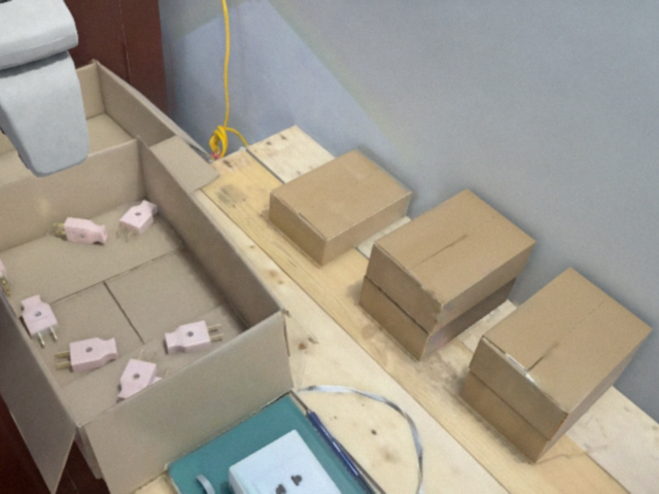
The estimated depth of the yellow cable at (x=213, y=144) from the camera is 1.054 m.
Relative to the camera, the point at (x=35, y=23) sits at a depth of 0.392 m.
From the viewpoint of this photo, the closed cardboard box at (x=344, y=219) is 0.802 m away.
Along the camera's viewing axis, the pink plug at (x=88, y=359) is 0.680 m out.
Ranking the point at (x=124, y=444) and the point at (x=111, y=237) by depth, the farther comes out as the point at (x=111, y=237).
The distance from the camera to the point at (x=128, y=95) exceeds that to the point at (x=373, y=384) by 0.290 m.
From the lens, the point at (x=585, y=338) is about 0.644 m away.
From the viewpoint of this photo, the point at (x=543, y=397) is 0.604 m away.
